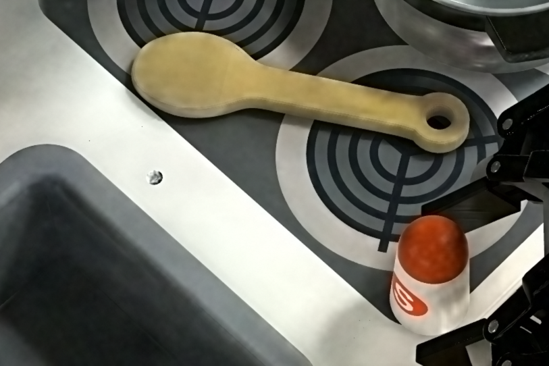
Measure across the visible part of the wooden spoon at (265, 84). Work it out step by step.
True span: about 15.6 cm
Opposite edges: (132, 66), (468, 113)
Apparent span = sqrt((468 - 132)^2 + (113 - 66)^2) = 339 px
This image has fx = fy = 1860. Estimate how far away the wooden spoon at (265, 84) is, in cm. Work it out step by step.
Depth = focal length * true span / apparent span = 1860 * 15.6 / 339 = 85.6 cm
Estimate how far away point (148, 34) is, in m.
0.876
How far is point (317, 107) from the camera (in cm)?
84.0
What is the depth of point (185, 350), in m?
0.839
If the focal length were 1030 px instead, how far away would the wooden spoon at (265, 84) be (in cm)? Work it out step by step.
Depth = focal length * true span / apparent span = 1030 * 15.6 / 339 = 47.4 cm
